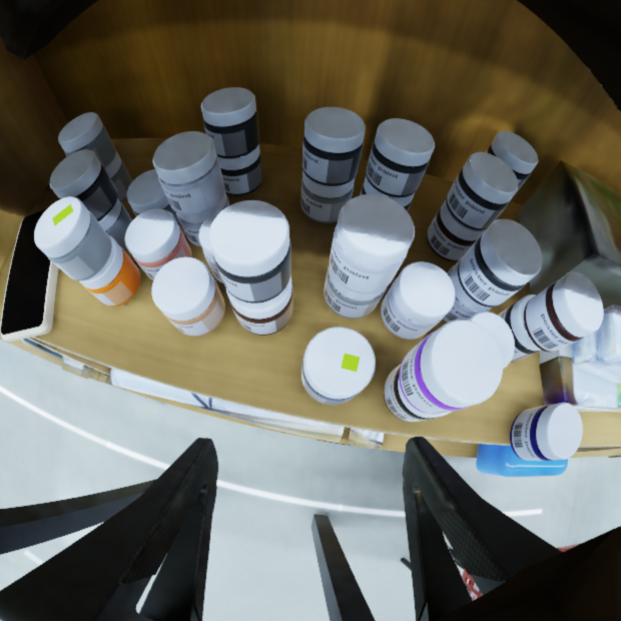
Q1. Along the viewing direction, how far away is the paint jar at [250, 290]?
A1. ~20 centimeters.

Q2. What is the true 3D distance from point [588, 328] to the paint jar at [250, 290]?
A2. ~23 centimeters.

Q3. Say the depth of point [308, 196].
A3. ~28 centimeters.

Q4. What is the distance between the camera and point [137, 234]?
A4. ~23 centimeters.

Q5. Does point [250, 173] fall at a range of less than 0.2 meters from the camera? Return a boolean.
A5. False

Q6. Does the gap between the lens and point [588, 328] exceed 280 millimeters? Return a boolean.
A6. False

